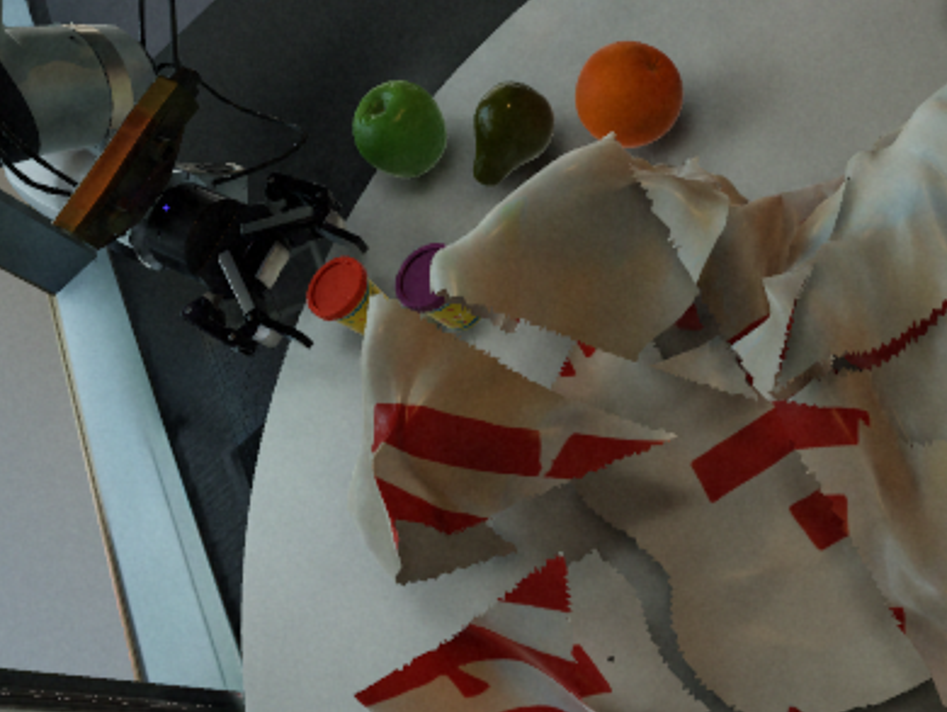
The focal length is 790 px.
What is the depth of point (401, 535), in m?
0.499
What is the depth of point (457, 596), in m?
0.512
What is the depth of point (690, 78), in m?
0.605
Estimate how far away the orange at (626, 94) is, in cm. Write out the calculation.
Physical span ≈ 7.7 cm
Edge pixels: (575, 94), (684, 94)
Span in the image = 684 - 575 = 109 px
Distance = focal length * physical span / span in the image = 790 * 7.7 / 109 = 55.8 cm
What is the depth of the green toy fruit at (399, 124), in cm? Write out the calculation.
Physical span ≈ 7.7 cm
Edge pixels: (399, 80), (399, 177)
Span in the image = 177 - 80 = 97 px
Distance = focal length * physical span / span in the image = 790 * 7.7 / 97 = 62.7 cm
